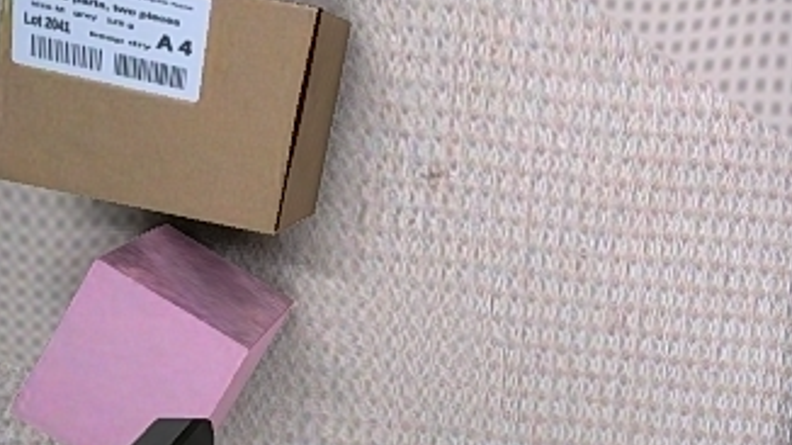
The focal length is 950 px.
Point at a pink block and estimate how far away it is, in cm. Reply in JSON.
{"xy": [98, 387], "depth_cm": 36.9}
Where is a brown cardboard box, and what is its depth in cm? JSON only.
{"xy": [180, 81], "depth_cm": 36.7}
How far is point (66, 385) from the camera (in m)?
0.369
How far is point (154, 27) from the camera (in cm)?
36.4
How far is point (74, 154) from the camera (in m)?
0.368
